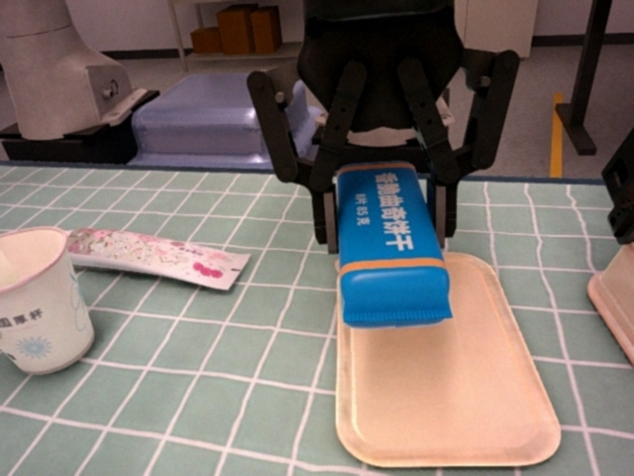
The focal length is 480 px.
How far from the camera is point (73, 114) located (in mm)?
711

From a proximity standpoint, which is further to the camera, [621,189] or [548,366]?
[548,366]

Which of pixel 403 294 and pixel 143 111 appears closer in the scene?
pixel 403 294

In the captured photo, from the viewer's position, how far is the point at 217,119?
68.2cm

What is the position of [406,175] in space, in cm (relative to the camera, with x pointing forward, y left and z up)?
(30.5, -5.7, 4.0)

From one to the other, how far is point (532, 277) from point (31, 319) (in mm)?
354

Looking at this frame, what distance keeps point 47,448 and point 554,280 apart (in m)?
0.364

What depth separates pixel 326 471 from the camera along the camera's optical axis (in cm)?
26.0

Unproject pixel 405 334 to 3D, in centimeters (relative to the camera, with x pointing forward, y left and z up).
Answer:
(33.6, -6.2, -6.7)

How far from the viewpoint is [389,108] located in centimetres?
24.8

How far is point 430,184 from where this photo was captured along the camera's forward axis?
0.884ft

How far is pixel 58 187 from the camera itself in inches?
22.77

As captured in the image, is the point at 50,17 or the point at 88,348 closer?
the point at 88,348

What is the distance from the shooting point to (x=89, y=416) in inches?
11.89

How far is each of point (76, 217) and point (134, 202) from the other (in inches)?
2.36

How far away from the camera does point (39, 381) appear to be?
0.329 meters

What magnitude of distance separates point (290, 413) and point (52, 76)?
24.63 inches
